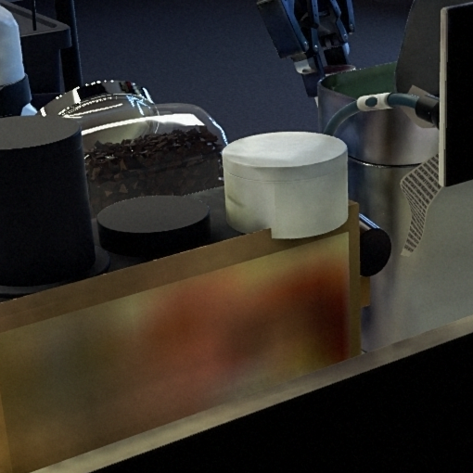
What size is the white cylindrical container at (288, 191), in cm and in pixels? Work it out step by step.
Actual size: about 7.5 cm
Edges: (224, 185), (347, 185)
Size in the image = 347 - 224 = 123 px
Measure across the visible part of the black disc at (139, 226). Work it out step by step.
Actual size: about 6.7 cm
Edges: (97, 226), (210, 226)
Size in the image = 210 - 97 = 113 px
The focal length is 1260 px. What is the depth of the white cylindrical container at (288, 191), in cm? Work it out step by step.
Distance = focal length * actual size / size in the image = 1260 * 7.5 / 123 = 76.8 cm
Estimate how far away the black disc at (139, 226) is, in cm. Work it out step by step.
Distance = focal length * actual size / size in the image = 1260 * 6.7 / 113 = 74.7 cm
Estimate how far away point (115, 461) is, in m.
0.707
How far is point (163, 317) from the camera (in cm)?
73.1
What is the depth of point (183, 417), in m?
0.765
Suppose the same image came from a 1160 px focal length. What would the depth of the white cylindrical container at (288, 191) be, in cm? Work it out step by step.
Distance = focal length * actual size / size in the image = 1160 * 7.5 / 123 = 70.7 cm
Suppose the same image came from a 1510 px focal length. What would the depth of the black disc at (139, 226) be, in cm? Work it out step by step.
Distance = focal length * actual size / size in the image = 1510 * 6.7 / 113 = 89.5 cm
